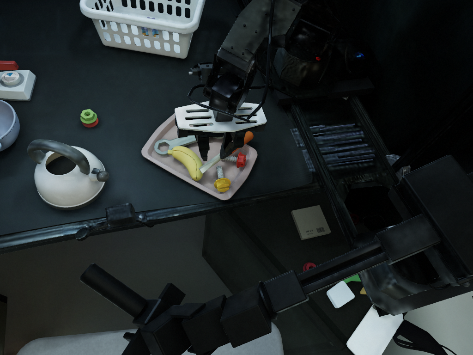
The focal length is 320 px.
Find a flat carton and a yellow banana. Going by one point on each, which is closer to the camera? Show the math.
Flat carton: at (312, 226), depth ≈ 80.8 cm
Yellow banana: at (193, 169), depth ≈ 64.0 cm
Compare the depths: 64.0 < 80.8
Answer: yellow banana
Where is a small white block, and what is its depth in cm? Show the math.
Location: (339, 298)
Opposite edges: (330, 300), (349, 288)
Apparent span = √((349 - 330)² + (300 - 288)²) = 22 px
True span ≈ 5.2 cm
Depth = focal length · true span / apparent span = 320 · 5.2 / 22 = 75.6 cm
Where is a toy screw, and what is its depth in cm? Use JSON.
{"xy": [223, 184], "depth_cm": 63.1}
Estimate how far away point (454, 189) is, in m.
0.280
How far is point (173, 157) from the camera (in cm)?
66.4
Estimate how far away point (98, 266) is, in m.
0.372
